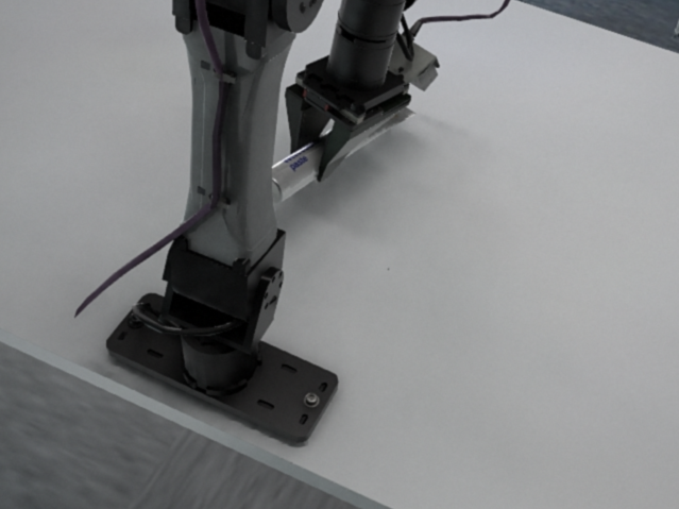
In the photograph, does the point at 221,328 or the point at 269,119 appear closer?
the point at 269,119

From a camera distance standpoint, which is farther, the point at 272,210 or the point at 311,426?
the point at 311,426

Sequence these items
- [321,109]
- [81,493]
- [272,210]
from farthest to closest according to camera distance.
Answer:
[81,493] → [321,109] → [272,210]

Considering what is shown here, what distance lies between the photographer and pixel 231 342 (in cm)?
74.2

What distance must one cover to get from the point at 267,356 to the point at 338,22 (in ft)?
1.02

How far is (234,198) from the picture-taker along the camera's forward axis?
0.66m

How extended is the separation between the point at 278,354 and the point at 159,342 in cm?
10.5

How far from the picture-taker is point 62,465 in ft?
5.19

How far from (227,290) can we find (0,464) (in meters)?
1.04

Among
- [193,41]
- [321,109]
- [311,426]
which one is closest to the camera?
[193,41]

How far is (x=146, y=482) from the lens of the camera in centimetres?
156.6

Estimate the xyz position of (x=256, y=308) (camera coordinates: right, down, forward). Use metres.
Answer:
(-0.064, 0.042, 0.724)

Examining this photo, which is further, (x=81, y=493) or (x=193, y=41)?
(x=81, y=493)

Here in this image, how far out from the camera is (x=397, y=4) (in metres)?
0.81

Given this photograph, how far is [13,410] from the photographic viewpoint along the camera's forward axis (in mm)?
1643

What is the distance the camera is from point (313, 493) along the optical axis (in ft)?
5.12

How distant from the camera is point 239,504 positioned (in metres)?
1.55

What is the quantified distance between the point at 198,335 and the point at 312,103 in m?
0.26

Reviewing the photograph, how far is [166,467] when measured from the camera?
1.58 meters

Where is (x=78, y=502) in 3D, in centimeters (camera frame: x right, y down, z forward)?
(-42.3, 40.1, 154.2)

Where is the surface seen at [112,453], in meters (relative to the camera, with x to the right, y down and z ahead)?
(-0.383, 0.335, 1.598)

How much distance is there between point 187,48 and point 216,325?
0.802 ft

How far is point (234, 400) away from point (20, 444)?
3.113ft
